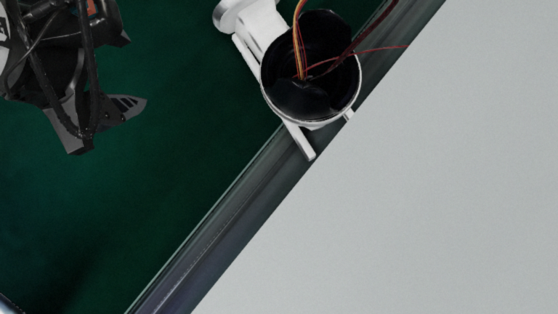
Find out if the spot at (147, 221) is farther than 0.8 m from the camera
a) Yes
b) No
a)
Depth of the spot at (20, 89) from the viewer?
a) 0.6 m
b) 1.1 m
b)
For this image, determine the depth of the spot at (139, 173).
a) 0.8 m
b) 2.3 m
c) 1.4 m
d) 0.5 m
c)
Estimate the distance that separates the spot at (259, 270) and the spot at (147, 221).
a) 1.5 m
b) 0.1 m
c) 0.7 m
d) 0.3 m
c)
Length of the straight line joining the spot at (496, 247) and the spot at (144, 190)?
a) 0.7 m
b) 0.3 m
a)
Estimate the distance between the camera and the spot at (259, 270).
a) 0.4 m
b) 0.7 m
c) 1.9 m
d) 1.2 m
b)
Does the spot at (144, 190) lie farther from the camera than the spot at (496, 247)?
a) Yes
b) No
a)
